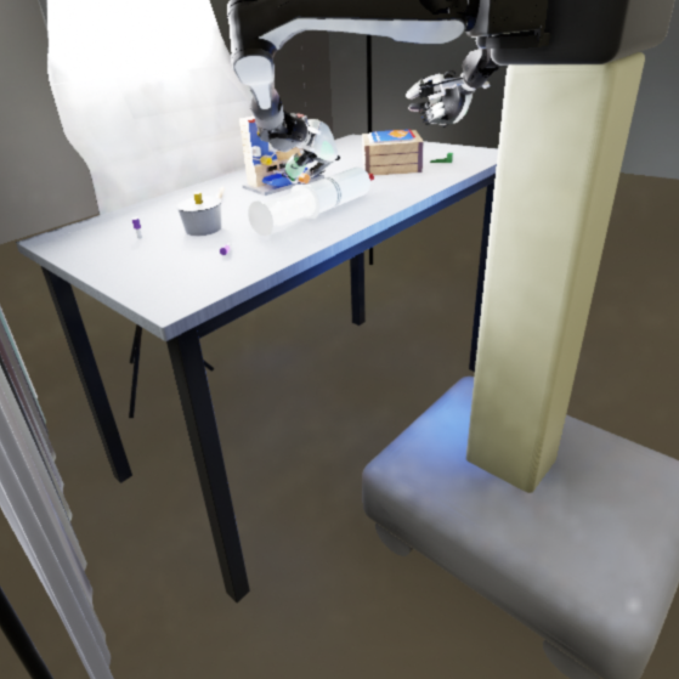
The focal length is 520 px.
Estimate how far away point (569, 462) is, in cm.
117.0
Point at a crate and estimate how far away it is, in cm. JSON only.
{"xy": [399, 158], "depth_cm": 136.9}
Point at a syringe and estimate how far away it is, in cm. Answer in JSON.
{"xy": [320, 198], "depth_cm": 110.9}
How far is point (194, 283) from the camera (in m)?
0.906
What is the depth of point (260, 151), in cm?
133.0
